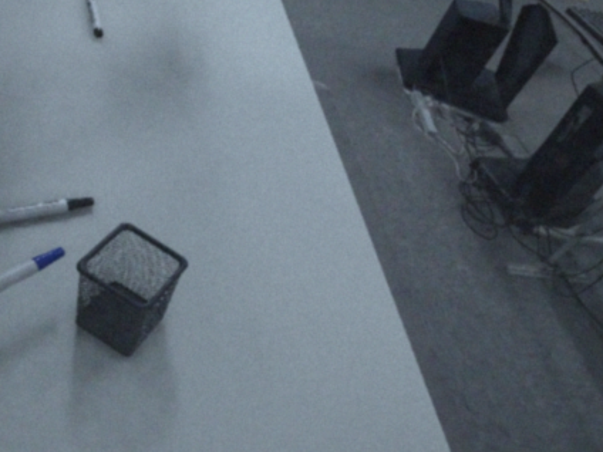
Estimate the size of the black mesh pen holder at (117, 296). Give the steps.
True size ≈ 11.9 cm
Edges: (91, 334), (154, 238)
Size in the image = √((154 - 91)² + (334 - 238)²) = 115 px
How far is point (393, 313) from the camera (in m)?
0.698
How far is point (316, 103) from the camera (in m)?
0.972
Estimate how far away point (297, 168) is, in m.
0.833
